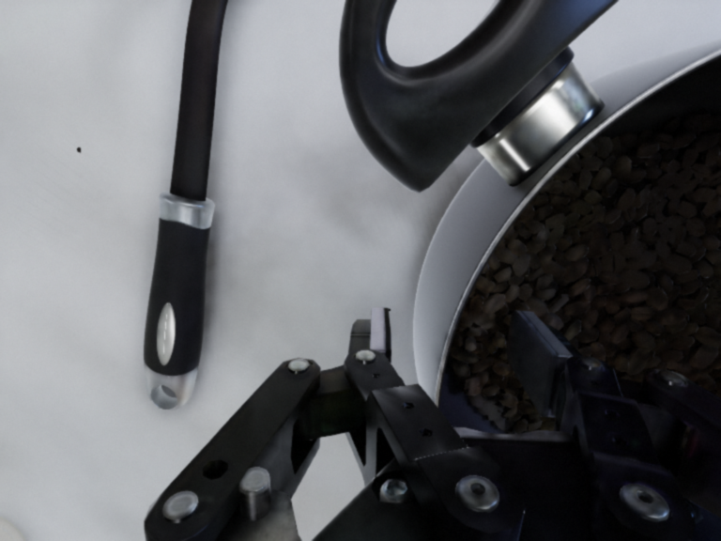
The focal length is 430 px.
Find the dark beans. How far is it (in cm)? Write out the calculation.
Pixel: (696, 124)
Edge pixels: (667, 119), (702, 236)
Size in pixels = sqrt((702 - 667)**2 + (236 - 119)**2) = 122 px
Real size ~ 6.2 cm
Depth = focal length * real size / size in pixels = 430 * 6.2 / 122 = 21.9 cm
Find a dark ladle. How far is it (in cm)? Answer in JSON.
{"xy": [188, 265], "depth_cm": 20.6}
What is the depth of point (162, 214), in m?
0.197
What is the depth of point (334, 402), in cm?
11.6
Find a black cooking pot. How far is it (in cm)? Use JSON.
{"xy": [489, 104], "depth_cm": 11.1}
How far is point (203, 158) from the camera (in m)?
0.193
